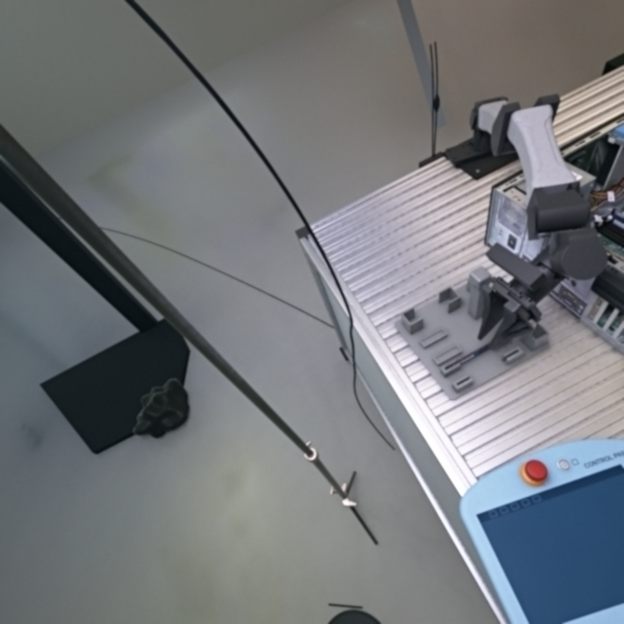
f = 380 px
Input: Range to the spot at (424, 415) (feet)?
Output: 2.4 feet
Input: Range to the spot at (328, 496) (feet)?
Output: 4.8 feet
Input: Range to the spot at (145, 322) (feet)?
Output: 7.0 feet
Input: Range to the spot at (407, 561) (feet)?
Output: 4.2 feet
Input: Range to the spot at (132, 488) (feet)?
Output: 5.5 feet
Input: Range to the spot at (347, 204) (feet)?
Output: 7.8 feet
Input: Next, the distance between the spot at (424, 415) and the spot at (353, 587). (Unit: feet)
Output: 3.0 feet
